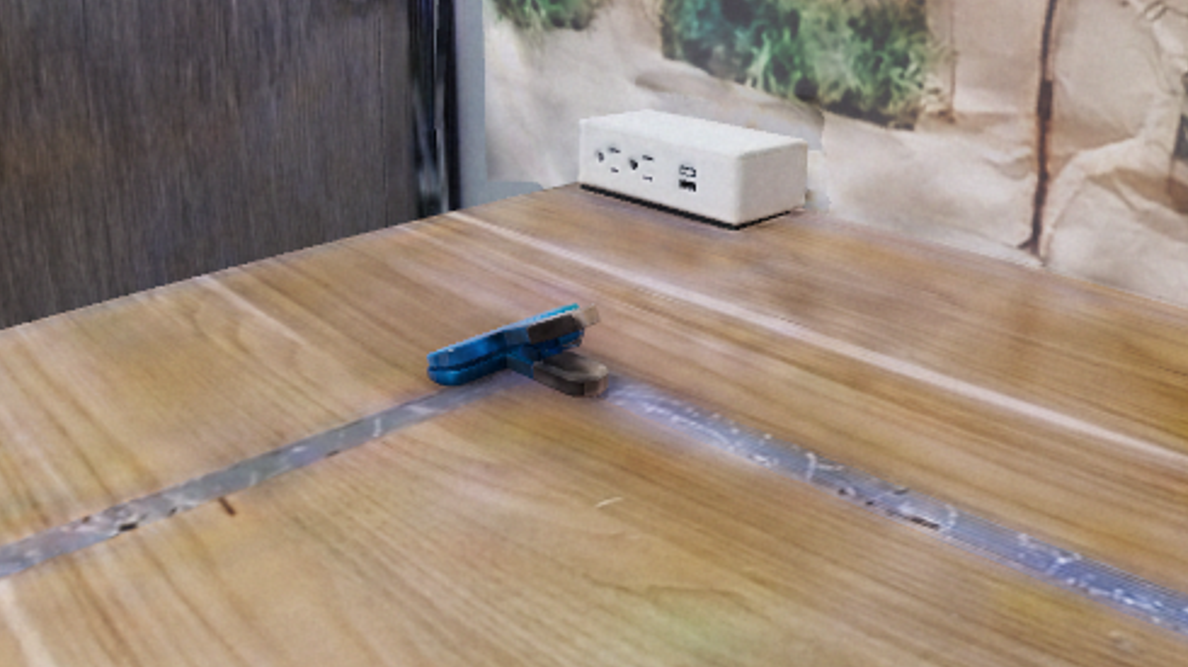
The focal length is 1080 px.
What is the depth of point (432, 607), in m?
0.294
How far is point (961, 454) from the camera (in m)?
0.383
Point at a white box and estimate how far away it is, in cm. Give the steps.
Location: (660, 156)
Edges: (580, 147), (804, 192)
Size in the image = √((804 − 580)² + (192 − 147)²) = 228 px
Physical size ≈ 15.2 cm
Distance = focal length × physical size / size in the image = 1080 × 15.2 / 228 = 72.0 cm
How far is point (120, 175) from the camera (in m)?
1.700
